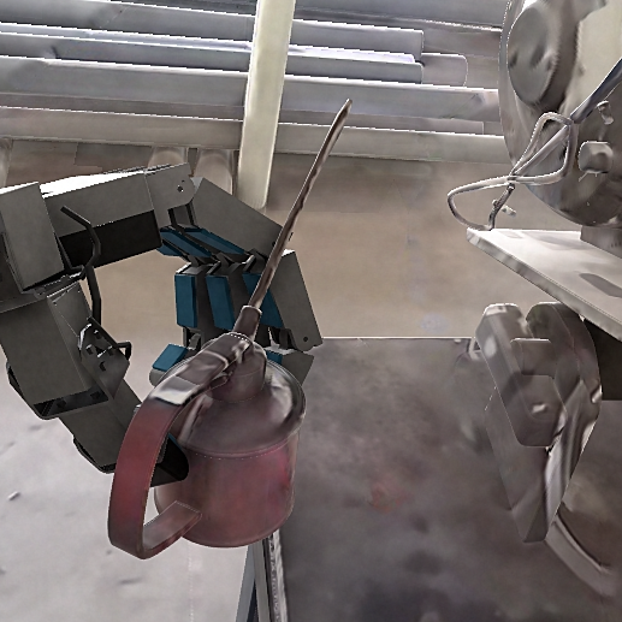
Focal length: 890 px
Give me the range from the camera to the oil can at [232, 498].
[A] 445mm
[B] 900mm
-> [A]
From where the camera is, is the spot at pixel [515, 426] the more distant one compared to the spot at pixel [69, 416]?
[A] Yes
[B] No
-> [A]
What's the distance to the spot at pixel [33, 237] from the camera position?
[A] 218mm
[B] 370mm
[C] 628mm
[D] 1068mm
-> [B]
